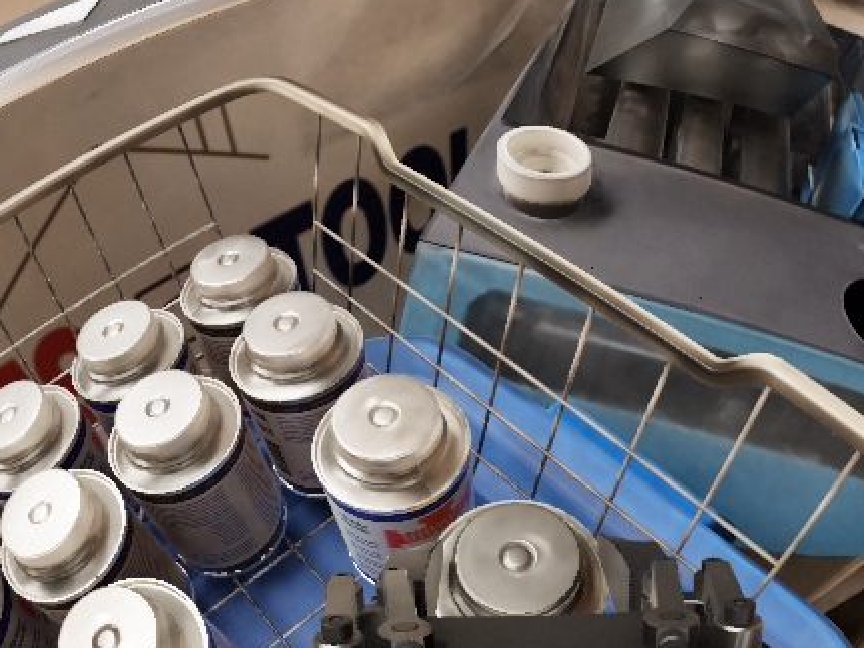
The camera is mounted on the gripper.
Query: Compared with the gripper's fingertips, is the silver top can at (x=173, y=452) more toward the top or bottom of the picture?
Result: Top.
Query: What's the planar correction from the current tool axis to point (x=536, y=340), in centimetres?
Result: 2.0 cm to the right, 7.3 cm up.
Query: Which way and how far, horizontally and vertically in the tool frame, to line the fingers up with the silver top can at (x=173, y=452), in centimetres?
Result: 14.3 cm to the left, 2.7 cm up.
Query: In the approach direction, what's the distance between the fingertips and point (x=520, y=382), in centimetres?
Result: Roughly 24.7 cm.
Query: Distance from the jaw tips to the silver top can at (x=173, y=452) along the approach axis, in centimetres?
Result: Roughly 2.5 cm.
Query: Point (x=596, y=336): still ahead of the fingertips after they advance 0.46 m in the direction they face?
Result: No.
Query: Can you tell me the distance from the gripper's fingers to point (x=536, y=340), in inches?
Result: Roughly 10.1 in.
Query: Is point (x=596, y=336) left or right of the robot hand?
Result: Right.
